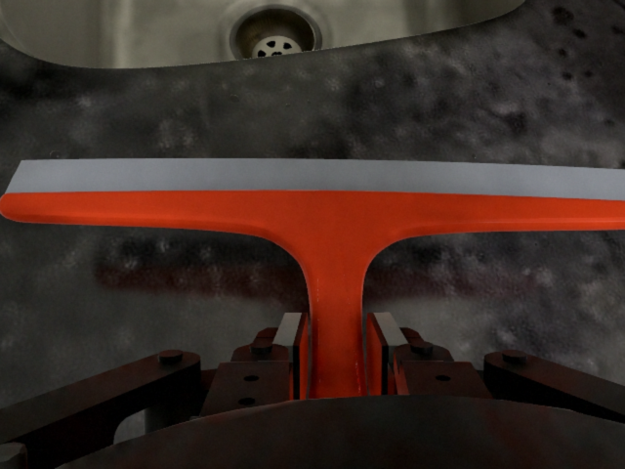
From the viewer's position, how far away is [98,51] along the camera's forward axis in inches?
19.70

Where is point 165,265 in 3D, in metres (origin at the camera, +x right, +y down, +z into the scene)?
(-0.066, 0.014, 0.229)

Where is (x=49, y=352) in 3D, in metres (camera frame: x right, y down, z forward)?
(-0.110, 0.049, 0.214)

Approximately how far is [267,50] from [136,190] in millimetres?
438

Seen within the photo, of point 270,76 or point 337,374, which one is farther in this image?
point 270,76

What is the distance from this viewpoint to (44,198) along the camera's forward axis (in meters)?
0.185

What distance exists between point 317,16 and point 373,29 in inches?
2.63

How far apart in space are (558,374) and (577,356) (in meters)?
0.142

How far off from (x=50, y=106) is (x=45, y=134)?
0.054 ft

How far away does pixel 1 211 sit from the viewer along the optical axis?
0.183m

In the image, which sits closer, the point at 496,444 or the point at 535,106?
the point at 496,444

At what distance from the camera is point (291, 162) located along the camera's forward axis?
0.200 m

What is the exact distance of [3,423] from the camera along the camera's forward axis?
0.253 ft

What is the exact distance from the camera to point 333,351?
0.144 meters

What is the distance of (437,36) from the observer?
11.00 inches

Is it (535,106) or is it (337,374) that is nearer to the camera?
(337,374)

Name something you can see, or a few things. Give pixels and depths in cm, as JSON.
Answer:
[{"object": "orange squeegee", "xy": [435, 195], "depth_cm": 18.6}]

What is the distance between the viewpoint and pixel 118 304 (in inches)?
8.73
